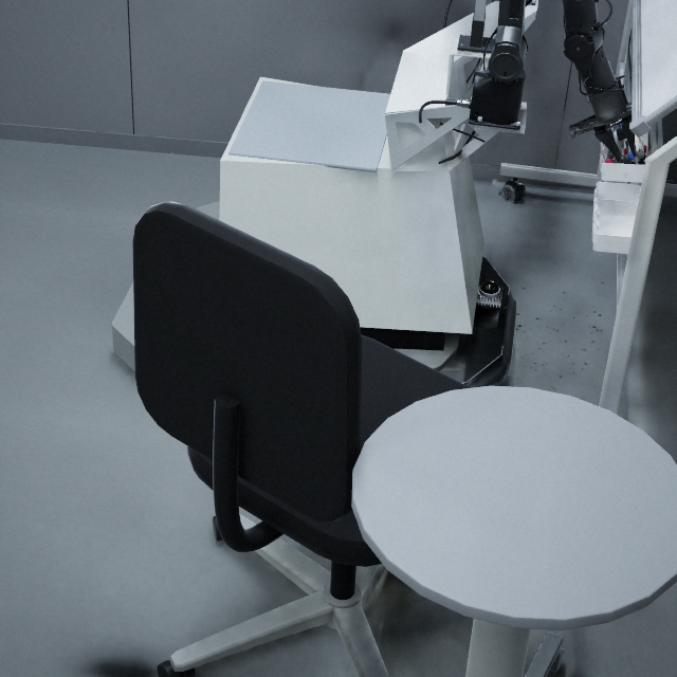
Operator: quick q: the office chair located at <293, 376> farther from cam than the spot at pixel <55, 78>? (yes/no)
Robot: no
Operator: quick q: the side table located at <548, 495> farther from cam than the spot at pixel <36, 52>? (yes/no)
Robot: no
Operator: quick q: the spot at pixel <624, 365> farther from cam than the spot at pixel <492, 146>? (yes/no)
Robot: no
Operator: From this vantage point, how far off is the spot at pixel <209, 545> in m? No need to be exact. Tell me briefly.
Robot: The range from the camera to the spot at pixel <209, 545> is 2.6 meters.
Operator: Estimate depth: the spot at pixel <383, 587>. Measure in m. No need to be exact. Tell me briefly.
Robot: The spot at pixel <383, 587> sits 2.5 meters from the camera.
